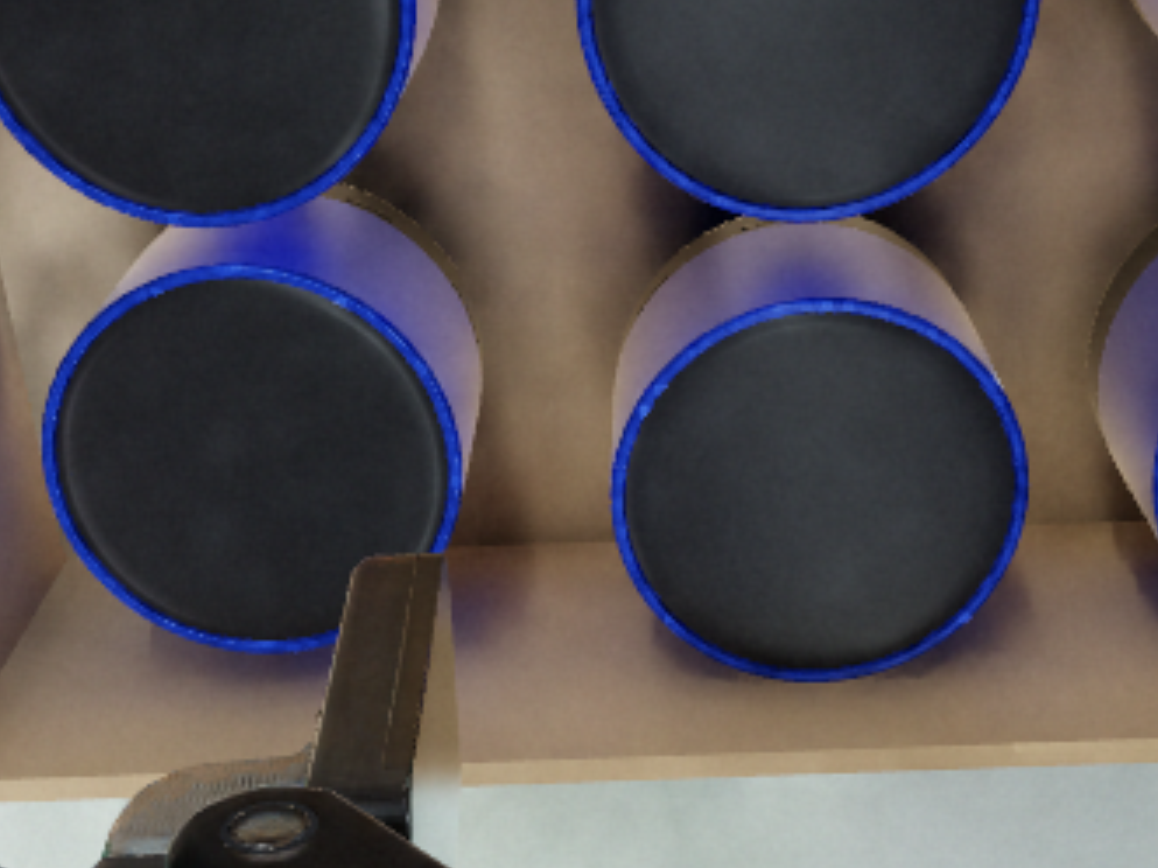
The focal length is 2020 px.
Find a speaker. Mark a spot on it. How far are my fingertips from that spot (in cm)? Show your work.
Where the fingertips would meet: at (965, 579), depth ~ 17.1 cm
Speaker: at (848, 463), depth ~ 28.4 cm
Ahead = object depth - fingertip depth = 28.4 - 17.1 = 11.3 cm
Right of the fingertips ~ 0.2 cm
Down from the fingertips ~ -1.6 cm
Total distance = sqrt(ahead**2 + right**2 + down**2) = sqrt(11.3**2 + 0.2**2 + (-1.6)**2) = 11.4 cm
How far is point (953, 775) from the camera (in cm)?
37.7
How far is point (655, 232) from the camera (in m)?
0.325
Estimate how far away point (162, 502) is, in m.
0.287
